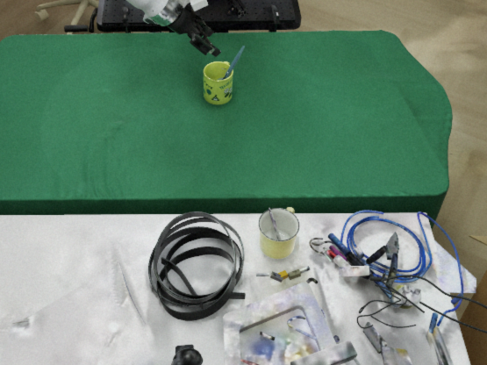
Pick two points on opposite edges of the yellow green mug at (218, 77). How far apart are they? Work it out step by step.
Physical size ≈ 12.5 cm
Opposite edges: (218, 61), (218, 104)
Apparent size = 104 − 61 = 43 px
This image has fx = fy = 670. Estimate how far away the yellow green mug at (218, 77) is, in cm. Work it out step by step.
Distance from the camera = focal length × physical size ÷ apparent size = 670 × 12.5 ÷ 43 = 194.8 cm
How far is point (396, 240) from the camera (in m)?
1.634
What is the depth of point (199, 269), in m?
1.595
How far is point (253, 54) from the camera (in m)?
2.117
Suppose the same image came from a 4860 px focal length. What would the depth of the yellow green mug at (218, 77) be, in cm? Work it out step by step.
Distance from the camera = focal length × physical size ÷ apparent size = 4860 × 12.5 ÷ 43 = 1412.8 cm
